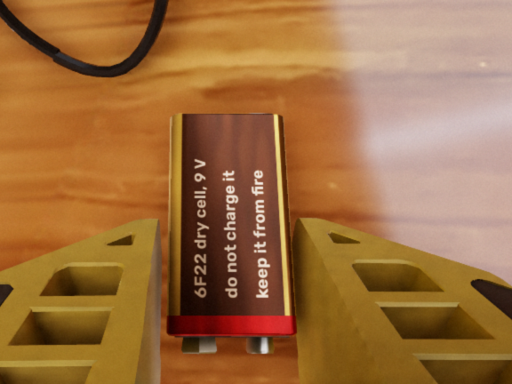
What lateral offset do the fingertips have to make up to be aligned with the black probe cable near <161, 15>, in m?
Left: 0.016 m
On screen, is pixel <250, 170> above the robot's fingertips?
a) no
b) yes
b) yes
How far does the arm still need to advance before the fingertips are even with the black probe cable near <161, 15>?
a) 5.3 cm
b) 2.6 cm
a) 5.3 cm
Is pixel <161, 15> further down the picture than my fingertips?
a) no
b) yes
a) no
